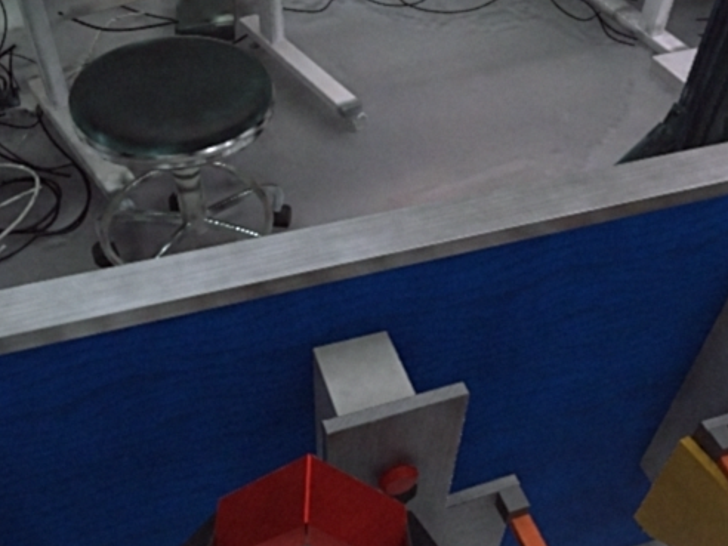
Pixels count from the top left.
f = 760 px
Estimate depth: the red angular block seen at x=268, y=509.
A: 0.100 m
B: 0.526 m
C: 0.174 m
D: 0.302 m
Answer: A
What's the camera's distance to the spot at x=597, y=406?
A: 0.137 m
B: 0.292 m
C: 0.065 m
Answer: B
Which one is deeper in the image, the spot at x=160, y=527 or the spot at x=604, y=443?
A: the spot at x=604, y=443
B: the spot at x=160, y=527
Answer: A
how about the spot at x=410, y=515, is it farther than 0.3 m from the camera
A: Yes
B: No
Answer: B
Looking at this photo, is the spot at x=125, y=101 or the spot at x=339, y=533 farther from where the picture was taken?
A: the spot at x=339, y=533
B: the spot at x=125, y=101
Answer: B
